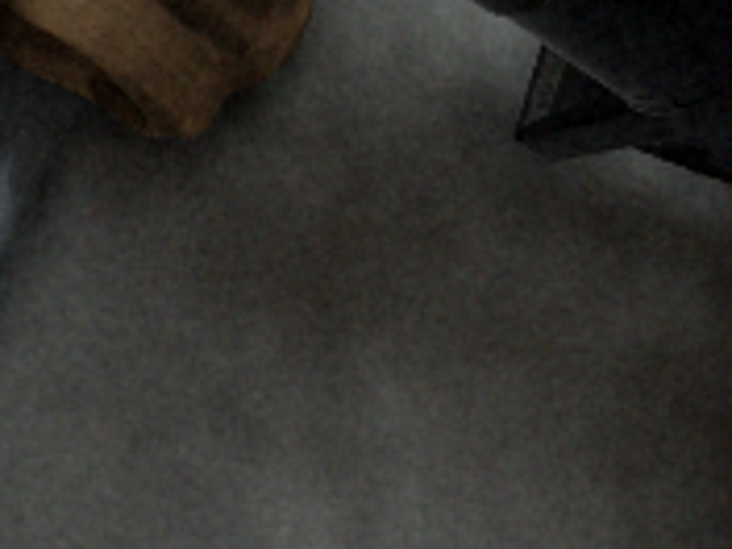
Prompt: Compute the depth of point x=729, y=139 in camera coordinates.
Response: 260 mm

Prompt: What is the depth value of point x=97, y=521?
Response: 216 mm

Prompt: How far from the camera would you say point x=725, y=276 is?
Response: 296 mm

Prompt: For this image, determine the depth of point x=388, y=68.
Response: 265 mm

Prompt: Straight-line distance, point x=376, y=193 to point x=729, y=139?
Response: 100 mm

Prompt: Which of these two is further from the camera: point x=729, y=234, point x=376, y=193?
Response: point x=729, y=234

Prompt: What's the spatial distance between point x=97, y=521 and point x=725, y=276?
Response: 213 mm

